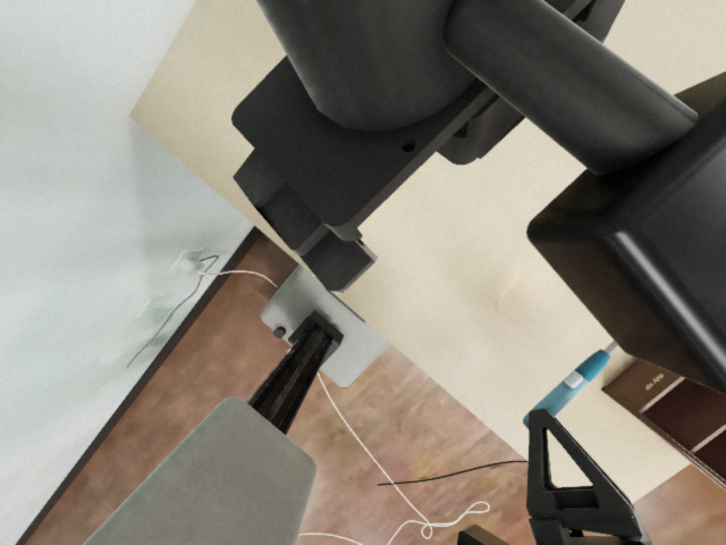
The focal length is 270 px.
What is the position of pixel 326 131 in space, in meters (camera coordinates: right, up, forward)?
(-0.011, 0.043, 0.083)

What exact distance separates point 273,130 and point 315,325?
2.988 feet

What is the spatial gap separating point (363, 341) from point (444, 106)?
3.386 ft

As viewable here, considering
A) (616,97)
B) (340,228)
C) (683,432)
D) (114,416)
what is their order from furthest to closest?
1. (114,416)
2. (683,432)
3. (340,228)
4. (616,97)

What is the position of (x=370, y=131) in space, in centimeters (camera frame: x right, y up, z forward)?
(0.2, 4.0, 7.8)

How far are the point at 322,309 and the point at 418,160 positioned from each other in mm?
1007

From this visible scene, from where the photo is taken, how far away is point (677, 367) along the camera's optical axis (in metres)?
0.05

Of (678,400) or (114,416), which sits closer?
(678,400)

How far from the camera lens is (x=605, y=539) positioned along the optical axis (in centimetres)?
22.9

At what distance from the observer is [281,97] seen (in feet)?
0.30

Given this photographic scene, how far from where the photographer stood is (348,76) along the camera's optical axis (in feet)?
0.20

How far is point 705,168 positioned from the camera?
39mm

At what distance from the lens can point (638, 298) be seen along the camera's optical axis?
0.04m

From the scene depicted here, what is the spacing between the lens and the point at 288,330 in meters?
1.08

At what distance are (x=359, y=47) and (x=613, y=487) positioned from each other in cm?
30.6

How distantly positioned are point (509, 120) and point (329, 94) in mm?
64

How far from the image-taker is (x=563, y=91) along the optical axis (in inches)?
1.84

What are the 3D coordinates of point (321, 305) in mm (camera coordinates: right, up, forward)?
(-159, -128, 1050)

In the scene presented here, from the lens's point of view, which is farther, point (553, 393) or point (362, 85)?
point (553, 393)

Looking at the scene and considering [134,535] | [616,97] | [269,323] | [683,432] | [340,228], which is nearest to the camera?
[616,97]

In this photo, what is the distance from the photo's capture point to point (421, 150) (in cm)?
7.2

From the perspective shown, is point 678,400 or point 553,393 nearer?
point 553,393

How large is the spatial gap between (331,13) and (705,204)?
67mm
